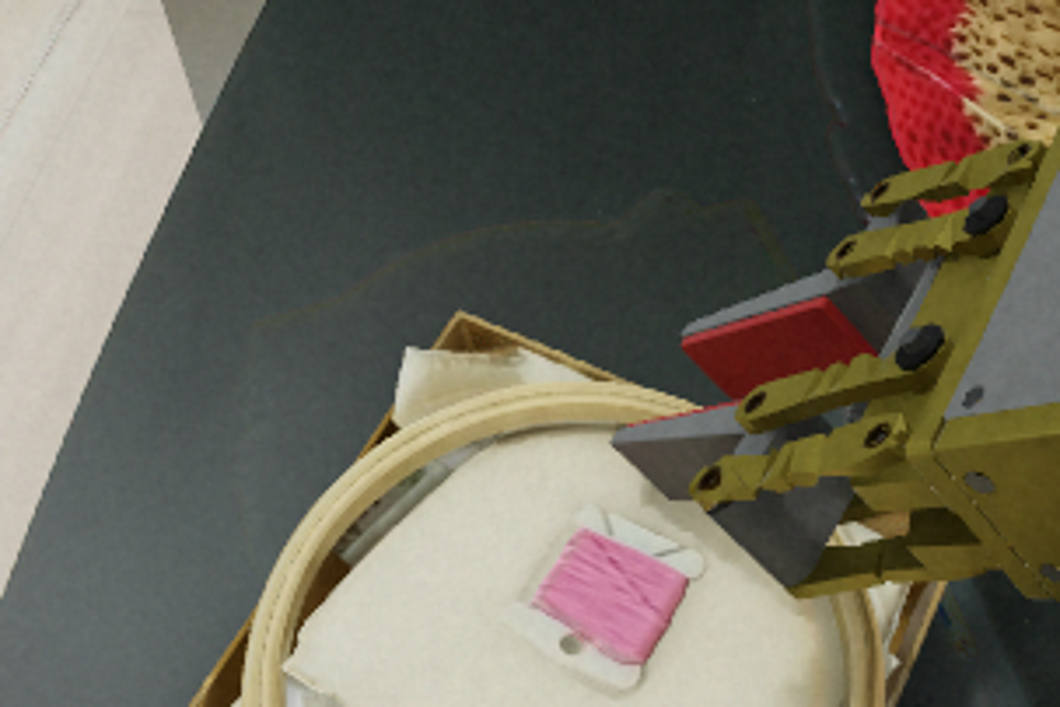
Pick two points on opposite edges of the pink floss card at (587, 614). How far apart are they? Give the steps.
Actual span ~ 4.1 cm
Edges: (557, 664), (642, 528)
Span in the image = sqrt((642 - 557)**2 + (664 - 528)**2) = 160 px
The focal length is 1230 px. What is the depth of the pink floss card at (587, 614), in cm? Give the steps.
Depth = focal length * actual span / span in the image = 1230 * 4.1 / 160 = 31.5 cm
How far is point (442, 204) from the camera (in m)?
0.441
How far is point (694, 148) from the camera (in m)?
0.448
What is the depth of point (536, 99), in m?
0.464
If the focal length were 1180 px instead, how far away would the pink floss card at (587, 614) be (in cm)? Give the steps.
Depth = focal length * actual span / span in the image = 1180 * 4.1 / 160 = 30.2 cm
